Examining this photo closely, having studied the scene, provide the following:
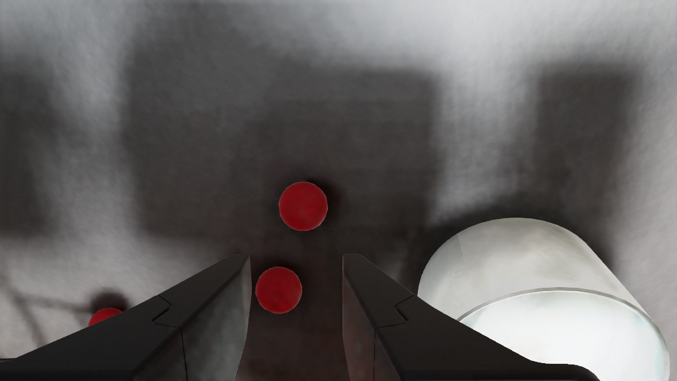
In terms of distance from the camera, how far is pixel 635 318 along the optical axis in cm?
19.9

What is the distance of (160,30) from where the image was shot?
0.192m

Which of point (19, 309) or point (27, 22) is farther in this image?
point (19, 309)

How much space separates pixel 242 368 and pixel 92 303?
4.9 cm

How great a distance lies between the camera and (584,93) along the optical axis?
19.9 centimetres

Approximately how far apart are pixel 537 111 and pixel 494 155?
0.016 metres

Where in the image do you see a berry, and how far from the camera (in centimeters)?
[274, 285], 21.3 centimeters

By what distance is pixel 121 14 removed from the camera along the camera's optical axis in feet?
0.623

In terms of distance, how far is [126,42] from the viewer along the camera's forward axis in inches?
7.61

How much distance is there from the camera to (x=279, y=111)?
0.661ft

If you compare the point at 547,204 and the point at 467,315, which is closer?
the point at 467,315

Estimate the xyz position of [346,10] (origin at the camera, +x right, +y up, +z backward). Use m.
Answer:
(0.002, 0.044, -0.189)

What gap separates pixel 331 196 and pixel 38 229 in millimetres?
83

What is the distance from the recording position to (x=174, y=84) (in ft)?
0.650

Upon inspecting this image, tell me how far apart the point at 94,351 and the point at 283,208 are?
0.095 meters

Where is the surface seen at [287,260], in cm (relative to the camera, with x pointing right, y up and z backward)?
(-1.4, -2.0, -22.2)

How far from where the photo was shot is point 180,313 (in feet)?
0.427
